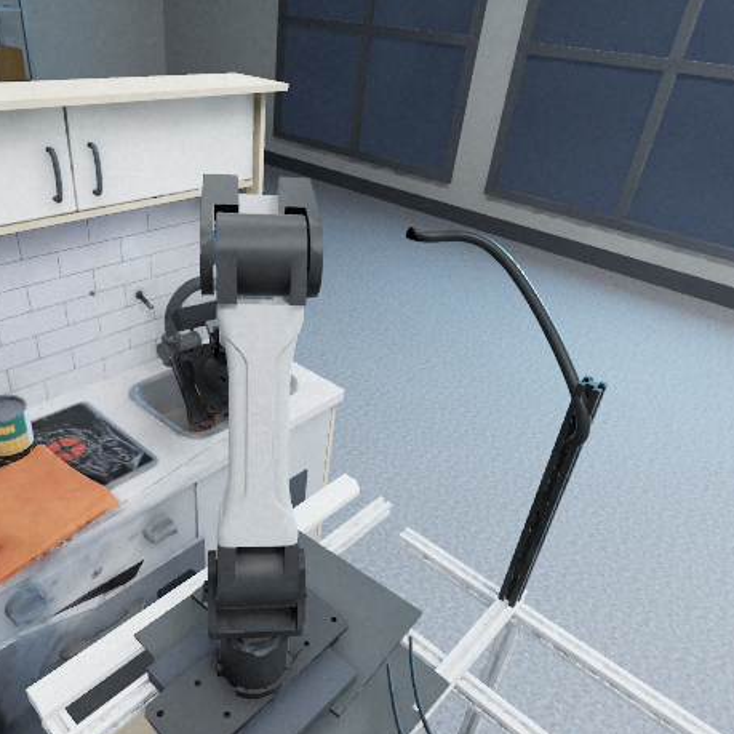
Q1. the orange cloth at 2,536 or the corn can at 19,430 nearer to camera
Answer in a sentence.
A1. Measured from the camera, the closer of the orange cloth at 2,536 and the corn can at 19,430 is the orange cloth.

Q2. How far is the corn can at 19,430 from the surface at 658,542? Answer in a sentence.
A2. A string stretched from the corn can at 19,430 to the surface at 658,542 would measure 161.3 centimeters.

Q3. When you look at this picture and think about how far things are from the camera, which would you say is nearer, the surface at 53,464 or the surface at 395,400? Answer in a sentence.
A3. Comparing the surface at 53,464 with the surface at 395,400, the nearer to the camera is the surface at 53,464.

